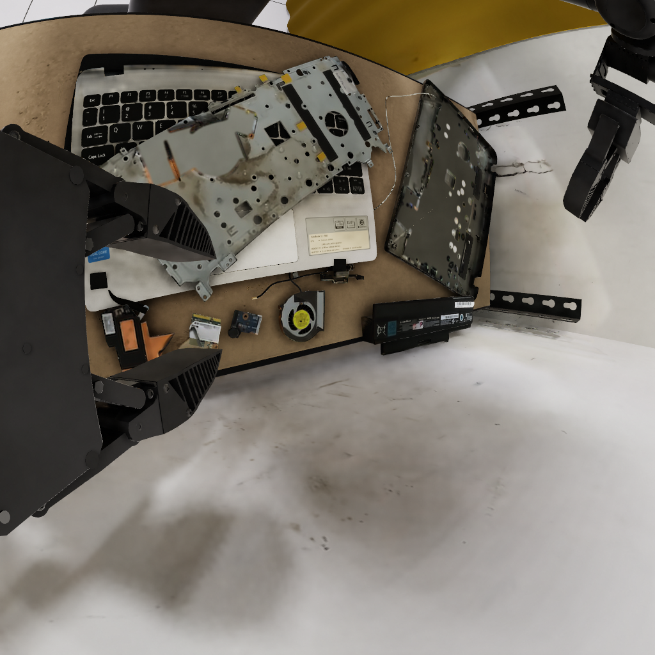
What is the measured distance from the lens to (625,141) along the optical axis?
20.7 centimetres

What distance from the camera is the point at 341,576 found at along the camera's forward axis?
103 millimetres

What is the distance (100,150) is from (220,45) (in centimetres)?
15.8

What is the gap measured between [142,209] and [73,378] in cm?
7.0

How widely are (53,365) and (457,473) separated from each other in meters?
0.19

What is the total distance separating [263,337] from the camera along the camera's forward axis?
11.63 inches

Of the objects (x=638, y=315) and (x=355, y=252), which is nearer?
(x=355, y=252)

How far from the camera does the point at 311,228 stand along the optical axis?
0.964 feet

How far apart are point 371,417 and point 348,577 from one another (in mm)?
143

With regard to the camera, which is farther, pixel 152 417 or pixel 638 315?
pixel 638 315

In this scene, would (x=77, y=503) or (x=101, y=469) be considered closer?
(x=101, y=469)

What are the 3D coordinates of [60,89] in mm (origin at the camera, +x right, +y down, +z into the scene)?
(-217, -193, 150)

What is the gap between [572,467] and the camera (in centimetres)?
14.5

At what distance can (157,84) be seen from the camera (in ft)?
0.62

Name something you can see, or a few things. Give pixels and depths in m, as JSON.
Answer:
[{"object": "small blue circuit board", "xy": [246, 325], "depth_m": 0.280}, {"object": "black laptop bottom case", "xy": [428, 204], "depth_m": 0.398}, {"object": "white green wifi card", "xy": [202, 329], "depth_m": 0.259}, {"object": "black laptop battery", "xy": [435, 316], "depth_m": 0.403}, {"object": "grey cooling fan", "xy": [300, 306], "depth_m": 0.306}, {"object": "heatsink plate", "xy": [129, 342], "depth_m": 0.220}]

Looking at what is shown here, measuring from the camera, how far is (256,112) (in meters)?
0.24

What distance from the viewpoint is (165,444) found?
199mm

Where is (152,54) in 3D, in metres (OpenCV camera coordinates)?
(-0.154, -0.240, 0.186)
